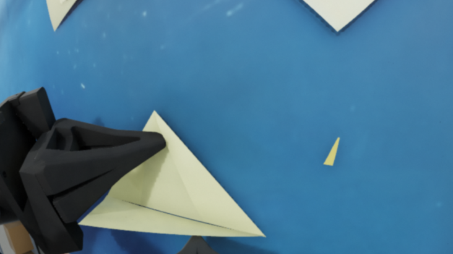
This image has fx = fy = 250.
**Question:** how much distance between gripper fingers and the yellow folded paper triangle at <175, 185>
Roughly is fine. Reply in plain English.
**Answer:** Straight-line range from the fingertips to the yellow folded paper triangle: 0.04 m.

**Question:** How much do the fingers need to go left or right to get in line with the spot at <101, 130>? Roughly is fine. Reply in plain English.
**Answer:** The side offset from the fingertips to the spot at <101, 130> works out to 0.06 m left.

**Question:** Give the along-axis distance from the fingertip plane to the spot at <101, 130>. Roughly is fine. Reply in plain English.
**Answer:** The along-axis distance from the fingertips to the spot at <101, 130> works out to 0.04 m.

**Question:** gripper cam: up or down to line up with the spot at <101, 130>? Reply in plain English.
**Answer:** Per the wrist feed, pointing the jaws at the spot at <101, 130> needs a move up.

